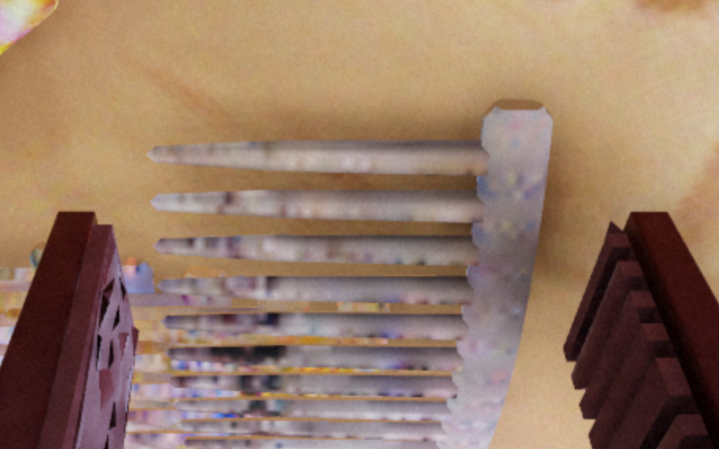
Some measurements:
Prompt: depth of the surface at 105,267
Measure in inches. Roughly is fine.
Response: About 3 inches

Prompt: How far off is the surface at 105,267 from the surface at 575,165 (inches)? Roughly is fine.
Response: About 2 inches

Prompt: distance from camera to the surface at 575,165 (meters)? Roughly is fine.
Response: About 0.09 meters

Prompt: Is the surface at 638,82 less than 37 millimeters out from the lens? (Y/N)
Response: N

